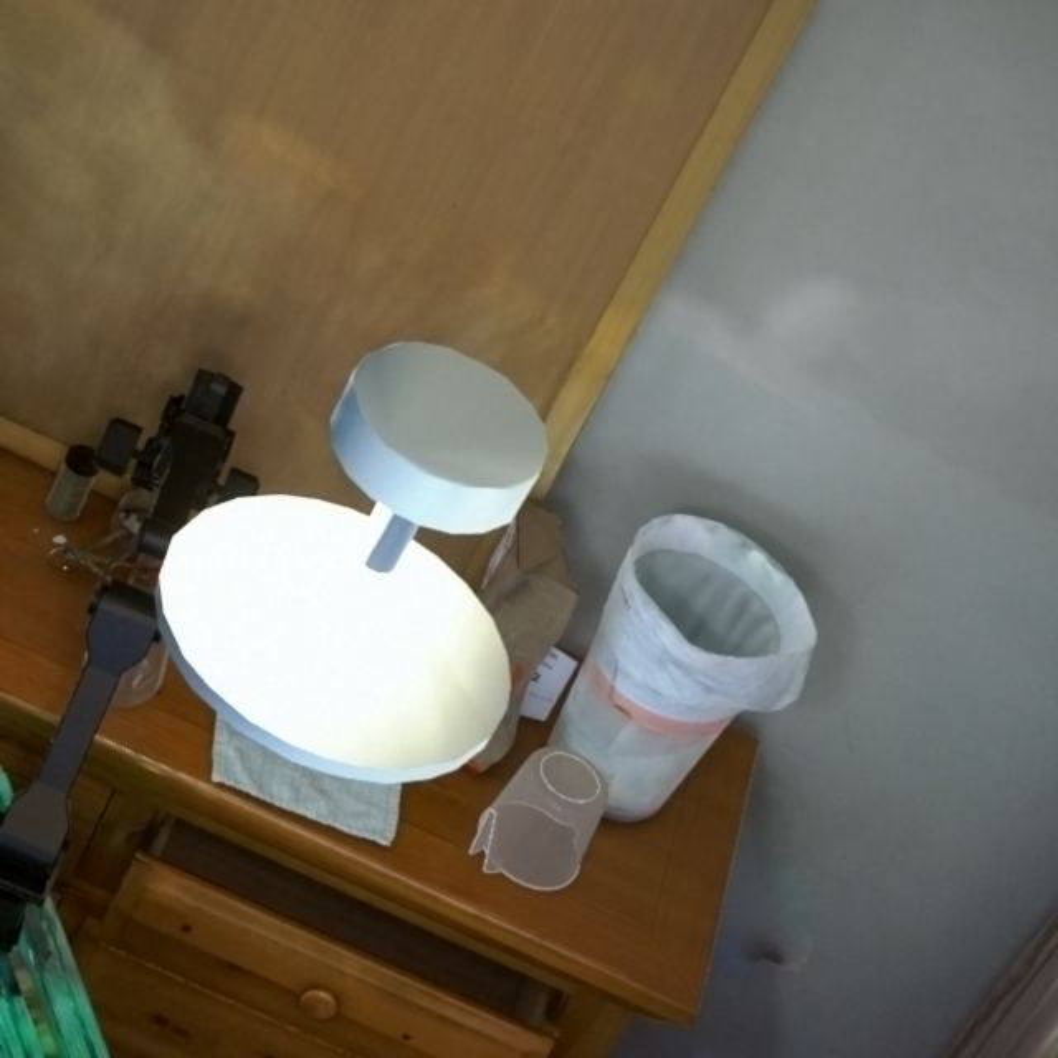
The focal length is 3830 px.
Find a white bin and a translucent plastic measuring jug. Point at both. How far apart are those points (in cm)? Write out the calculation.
White bin: at (676, 609), depth ≈ 453.7 cm
Translucent plastic measuring jug: at (531, 837), depth ≈ 436.0 cm
Difference in the image plane ≈ 30.9 cm
Depth difference = 453.7 - 436.0 = 17.7 cm
Total distance = sqrt(difference in the image plane^2 + depth difference^2) = sqrt(30.9^2 + 17.7^2) = 35.6 cm
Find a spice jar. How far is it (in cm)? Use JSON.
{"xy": [65, 505], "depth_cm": 450.8}
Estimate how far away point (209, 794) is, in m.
4.307
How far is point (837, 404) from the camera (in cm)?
448.5
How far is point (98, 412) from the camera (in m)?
4.528
